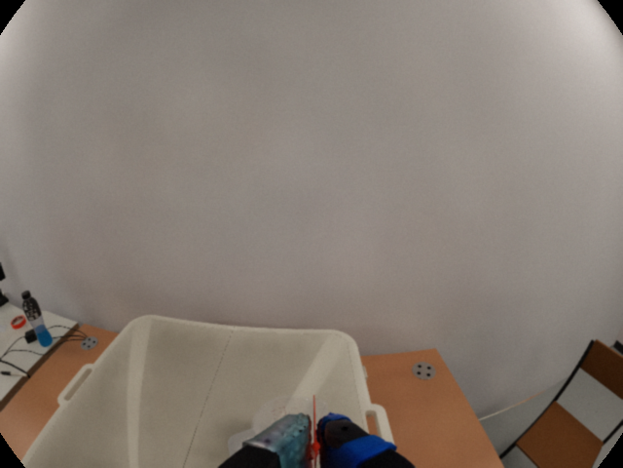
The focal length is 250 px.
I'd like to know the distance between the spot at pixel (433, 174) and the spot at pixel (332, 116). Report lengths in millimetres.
I get 302 mm.

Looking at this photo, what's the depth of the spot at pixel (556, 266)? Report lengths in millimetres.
717 mm.

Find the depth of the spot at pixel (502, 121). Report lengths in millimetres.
Maybe 560 mm.

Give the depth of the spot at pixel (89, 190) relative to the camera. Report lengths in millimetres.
It's about 584 mm away.

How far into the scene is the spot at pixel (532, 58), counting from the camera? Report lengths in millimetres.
Its depth is about 485 mm.

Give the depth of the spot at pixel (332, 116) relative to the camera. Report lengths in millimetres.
The spot at pixel (332, 116) sits about 563 mm away.

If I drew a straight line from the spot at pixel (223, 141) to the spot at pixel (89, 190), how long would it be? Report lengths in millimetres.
About 500 mm, straight-line.

